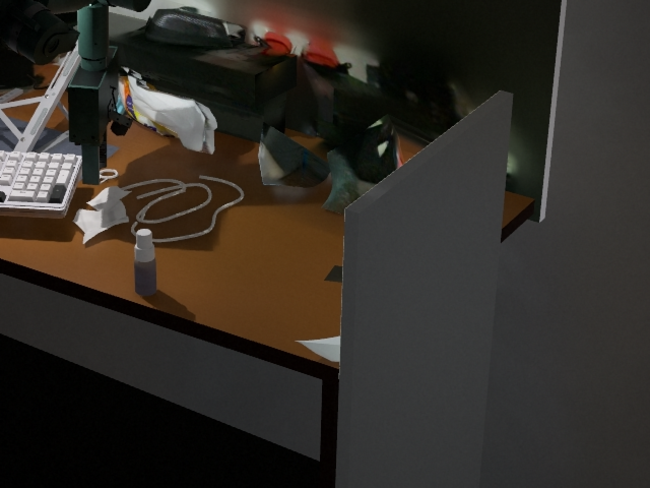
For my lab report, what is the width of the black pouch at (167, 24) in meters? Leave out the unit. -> 0.05
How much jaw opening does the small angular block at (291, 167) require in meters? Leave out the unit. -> 0.08
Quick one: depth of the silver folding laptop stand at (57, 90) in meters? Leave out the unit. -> 2.70
